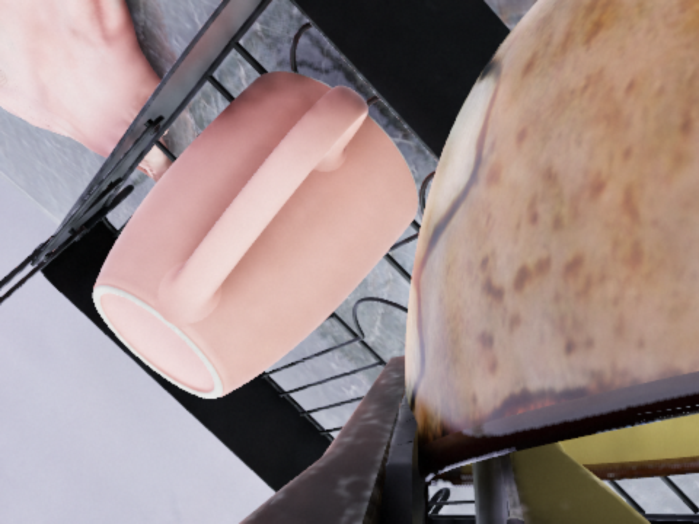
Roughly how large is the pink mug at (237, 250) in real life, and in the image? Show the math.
Physical span ≈ 12.1 cm
Endpoints: (135, 353), (371, 117)
Apparent span = √((371 − 135)² + (353 − 117)²) = 334 px
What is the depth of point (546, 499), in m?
0.10
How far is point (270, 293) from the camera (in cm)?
37.1
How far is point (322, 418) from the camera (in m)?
0.75
